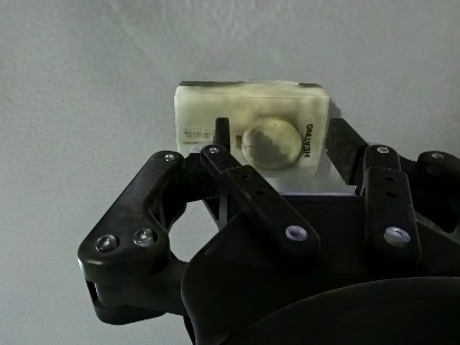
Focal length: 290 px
To get the tool pointing straight at the spot at pixel column 8, row 19, which way do I go and by how much? In inches, please. Round it.

8 inches left and 2 inches up

How far off is the spot at pixel column 270, row 73 from the hand's fingertips? In inches, please. Round it.

Around 3 inches

In the direction the gripper is pointing, how far off is the spot at pixel column 8, row 19? In inches, please. Round it.

Around 3 inches

